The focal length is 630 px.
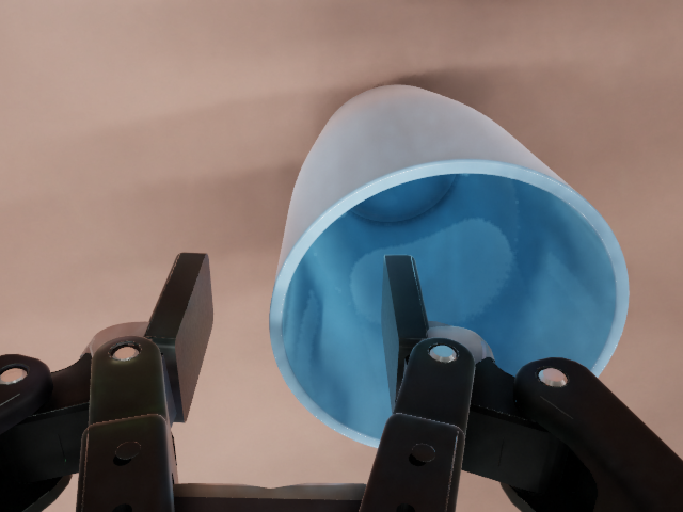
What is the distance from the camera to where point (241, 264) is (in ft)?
0.816

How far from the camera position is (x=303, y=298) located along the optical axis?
0.171 metres

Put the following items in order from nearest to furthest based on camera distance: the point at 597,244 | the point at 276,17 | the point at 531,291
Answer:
the point at 597,244, the point at 531,291, the point at 276,17

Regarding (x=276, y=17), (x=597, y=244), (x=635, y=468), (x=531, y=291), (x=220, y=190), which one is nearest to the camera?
(x=635, y=468)

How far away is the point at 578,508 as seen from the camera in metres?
0.113

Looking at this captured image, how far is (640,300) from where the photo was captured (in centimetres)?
26.8

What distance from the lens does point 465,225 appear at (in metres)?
0.218

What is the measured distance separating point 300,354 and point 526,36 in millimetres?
135

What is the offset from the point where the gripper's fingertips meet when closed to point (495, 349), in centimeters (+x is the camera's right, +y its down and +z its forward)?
(5.3, 1.8, 1.6)

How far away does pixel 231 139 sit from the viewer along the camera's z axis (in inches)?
8.79

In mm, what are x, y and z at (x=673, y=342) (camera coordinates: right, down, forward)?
(147, 38, 280)

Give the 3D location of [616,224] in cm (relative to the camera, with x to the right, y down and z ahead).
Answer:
(10.8, -1.2, 24.9)

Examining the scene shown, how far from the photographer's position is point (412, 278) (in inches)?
5.61

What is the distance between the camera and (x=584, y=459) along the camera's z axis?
9.8cm

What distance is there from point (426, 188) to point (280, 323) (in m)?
0.115

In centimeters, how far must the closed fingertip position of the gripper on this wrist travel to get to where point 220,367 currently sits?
12.8

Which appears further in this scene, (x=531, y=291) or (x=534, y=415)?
(x=531, y=291)

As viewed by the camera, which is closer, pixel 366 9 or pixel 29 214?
pixel 366 9

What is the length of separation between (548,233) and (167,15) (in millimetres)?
137

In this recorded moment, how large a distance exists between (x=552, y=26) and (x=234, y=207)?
128mm

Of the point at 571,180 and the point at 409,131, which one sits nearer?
the point at 409,131

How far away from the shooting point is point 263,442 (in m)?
0.298

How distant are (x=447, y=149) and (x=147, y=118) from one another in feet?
0.433

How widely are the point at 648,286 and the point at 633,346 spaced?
0.103 ft

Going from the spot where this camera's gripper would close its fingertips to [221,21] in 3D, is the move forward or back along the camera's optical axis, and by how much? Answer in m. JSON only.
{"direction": "forward", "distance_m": 0.043}

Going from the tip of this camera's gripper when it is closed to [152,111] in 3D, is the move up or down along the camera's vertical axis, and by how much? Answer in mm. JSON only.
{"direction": "up", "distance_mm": 59}

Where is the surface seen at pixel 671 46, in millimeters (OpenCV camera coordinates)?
(112, -71, 216)
